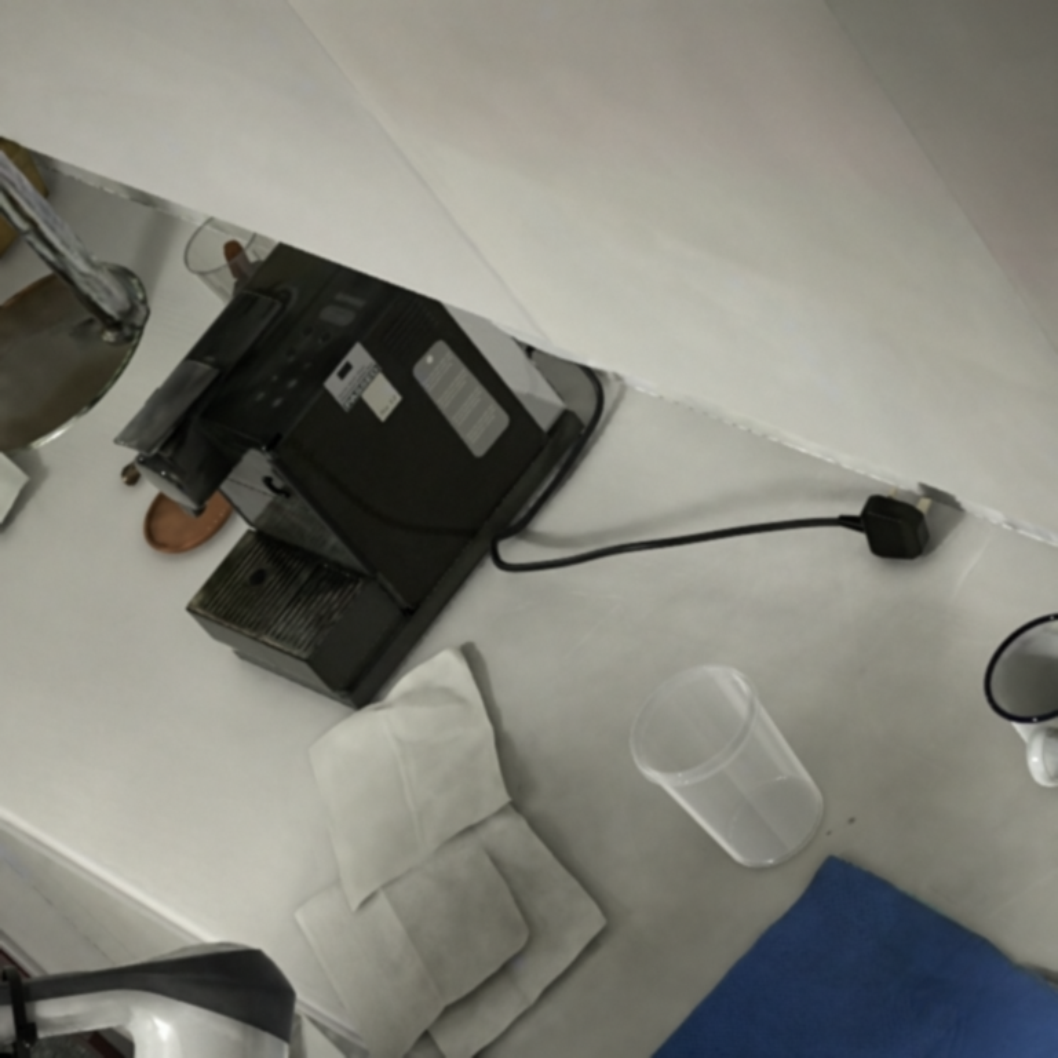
The real-world length of the clear container comes to approximately 0.15 m.
The breadth of the clear container is about 0.09 m.
The black plug located at 882,520 lies at a distance from the clear container located at 755,792 of about 0.27 m.
Along the camera's viewing axis, the folded paper towel located at 471,920 is 3.01 m out.
Seen from the camera, the black plug lies at a depth of 3.00 m.
